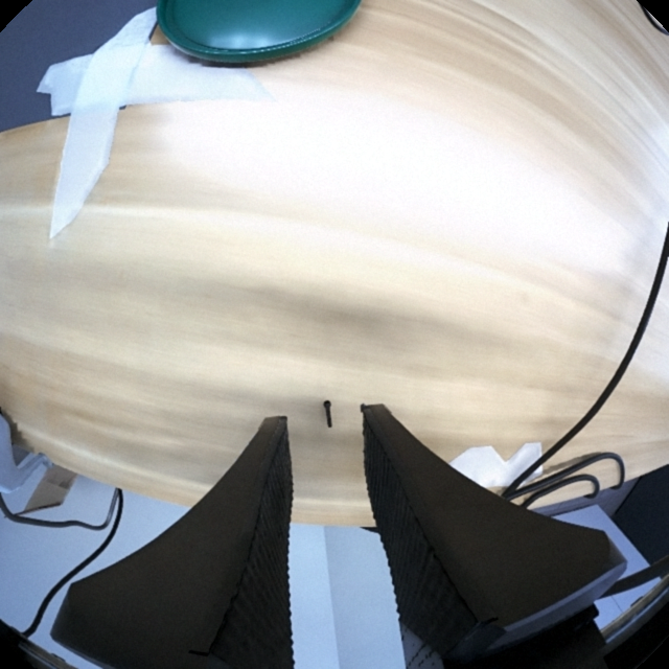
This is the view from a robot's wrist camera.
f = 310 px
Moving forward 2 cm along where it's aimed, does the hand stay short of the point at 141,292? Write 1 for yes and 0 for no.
1
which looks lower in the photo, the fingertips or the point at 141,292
the fingertips
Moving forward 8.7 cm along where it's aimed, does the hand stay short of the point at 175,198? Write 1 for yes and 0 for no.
0
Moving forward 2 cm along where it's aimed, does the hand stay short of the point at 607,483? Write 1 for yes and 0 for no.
1
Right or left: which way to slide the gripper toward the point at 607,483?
right
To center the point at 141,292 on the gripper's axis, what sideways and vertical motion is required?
73 mm left; 37 mm up
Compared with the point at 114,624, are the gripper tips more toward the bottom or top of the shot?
top
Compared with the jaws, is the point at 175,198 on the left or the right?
left
